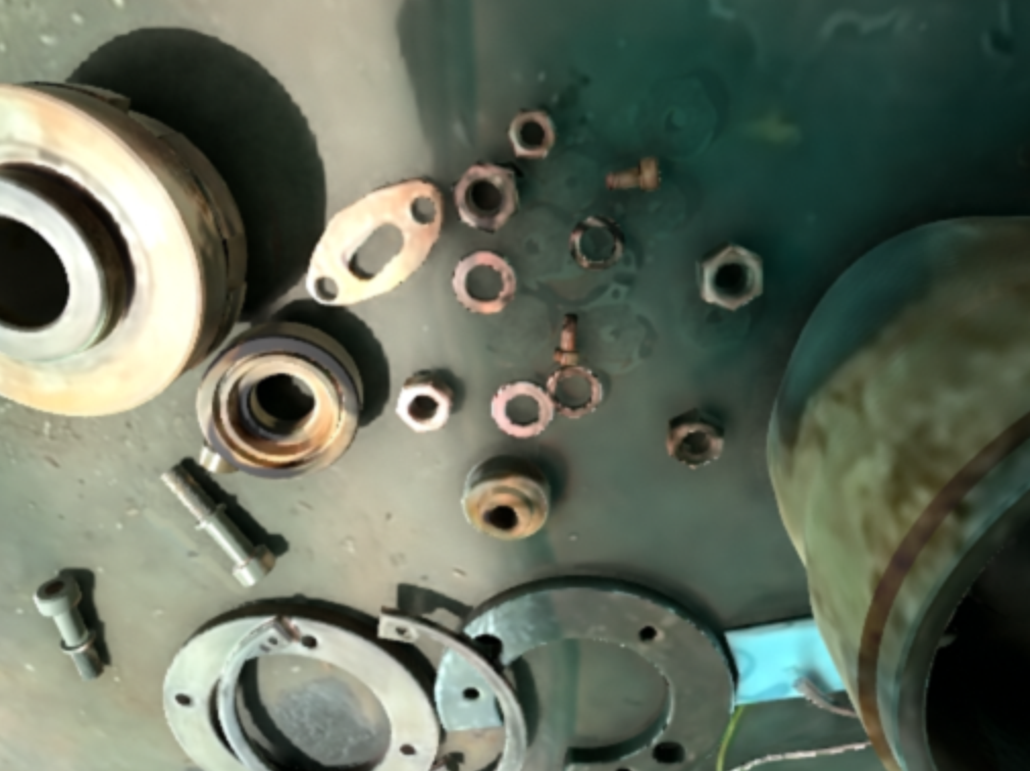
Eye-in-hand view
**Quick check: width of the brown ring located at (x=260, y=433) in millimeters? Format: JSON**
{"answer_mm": 34}

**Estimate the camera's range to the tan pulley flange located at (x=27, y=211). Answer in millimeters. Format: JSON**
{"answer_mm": 107}

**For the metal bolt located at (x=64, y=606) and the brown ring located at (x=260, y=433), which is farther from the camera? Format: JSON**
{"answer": "metal bolt"}

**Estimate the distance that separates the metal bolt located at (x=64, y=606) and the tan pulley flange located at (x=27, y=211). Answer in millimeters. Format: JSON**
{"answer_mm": 123}

